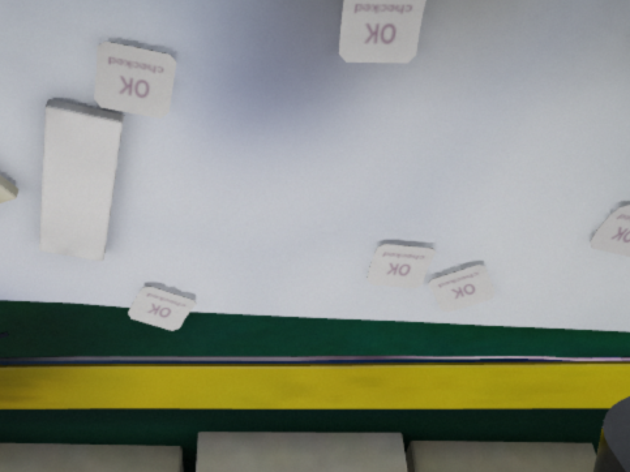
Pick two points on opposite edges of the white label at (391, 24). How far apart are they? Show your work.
True span ≈ 2.1 cm
Endpoints: (340, 23), (421, 25)
Span in pixels = √((421 - 340)² + (25 - 23)²) = 81 px
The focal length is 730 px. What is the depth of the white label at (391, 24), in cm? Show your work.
Distance from the camera = focal length · true span / span in pixels = 730 · 2.1 / 81 = 18.9 cm
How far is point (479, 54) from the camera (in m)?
0.198
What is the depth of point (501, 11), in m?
0.189
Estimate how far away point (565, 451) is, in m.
0.369
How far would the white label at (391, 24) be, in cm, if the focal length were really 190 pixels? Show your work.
Distance from the camera = focal length · true span / span in pixels = 190 · 2.1 / 81 = 4.9 cm
